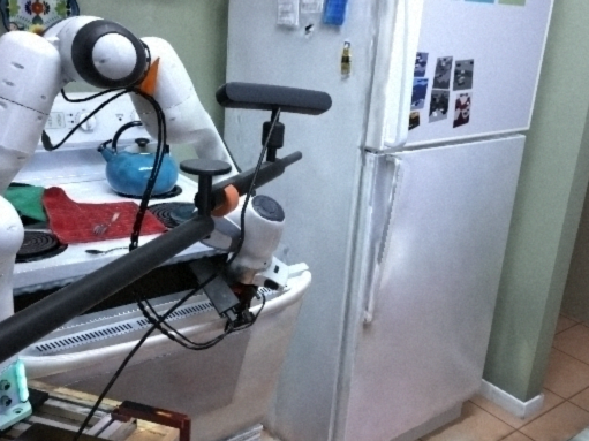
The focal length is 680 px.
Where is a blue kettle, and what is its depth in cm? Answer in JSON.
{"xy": [129, 173], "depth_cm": 184.1}
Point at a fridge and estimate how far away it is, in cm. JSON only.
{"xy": [428, 354], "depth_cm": 223.7}
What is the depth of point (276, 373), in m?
1.872
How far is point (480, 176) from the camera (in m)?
2.121
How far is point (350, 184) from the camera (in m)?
1.869
